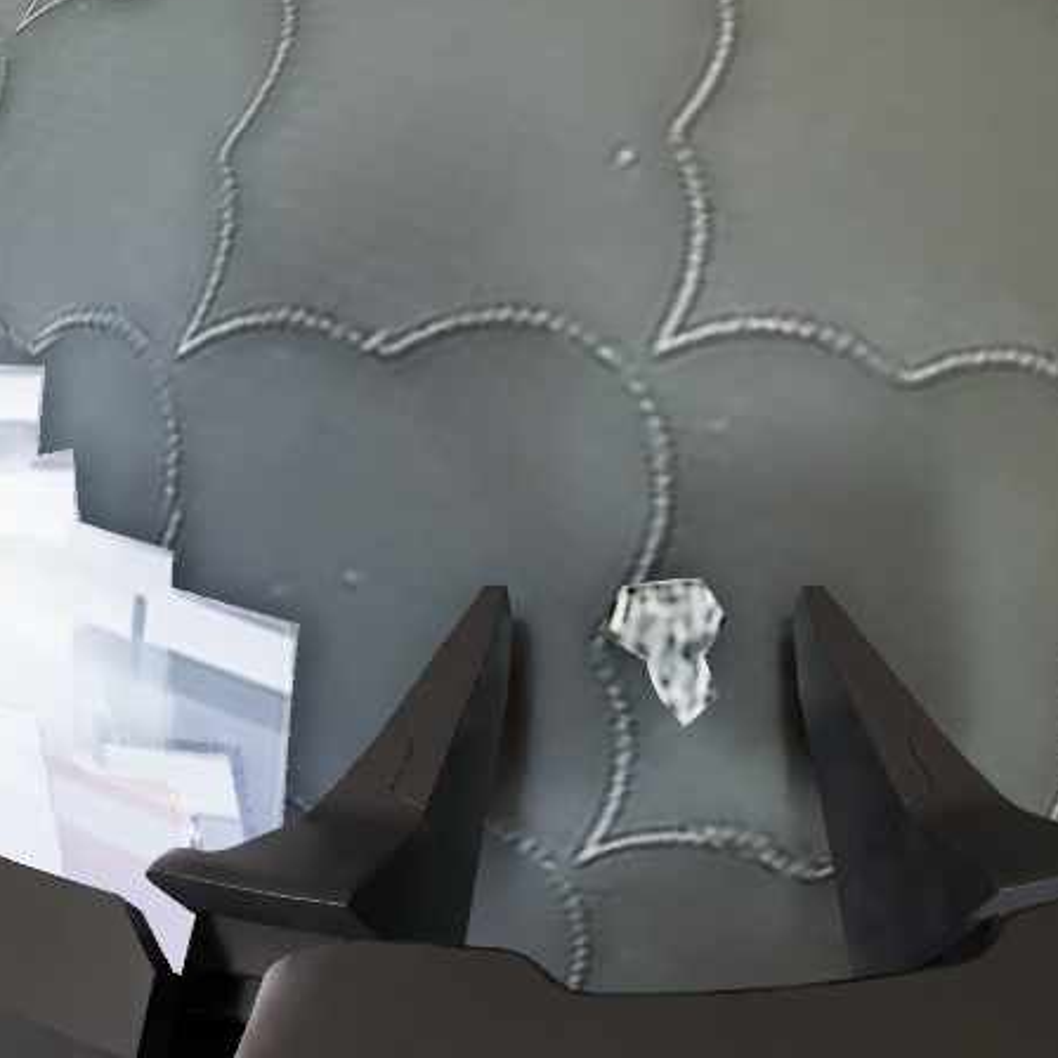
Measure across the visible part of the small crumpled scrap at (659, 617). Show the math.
True size ≈ 2.6 cm
Edge pixels: (632, 586), (710, 677)
Size in the image = √((710 - 632)² + (677 - 586)²) = 120 px
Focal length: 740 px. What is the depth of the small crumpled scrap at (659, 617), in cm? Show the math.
Distance = focal length · true size / size in the image = 740 · 2.6 / 120 = 16.0 cm
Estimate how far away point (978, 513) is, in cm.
15.3
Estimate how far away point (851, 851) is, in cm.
10.7
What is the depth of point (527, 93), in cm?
15.7
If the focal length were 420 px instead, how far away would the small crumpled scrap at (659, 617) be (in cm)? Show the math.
Distance = focal length · true size / size in the image = 420 · 2.6 / 120 = 9.1 cm
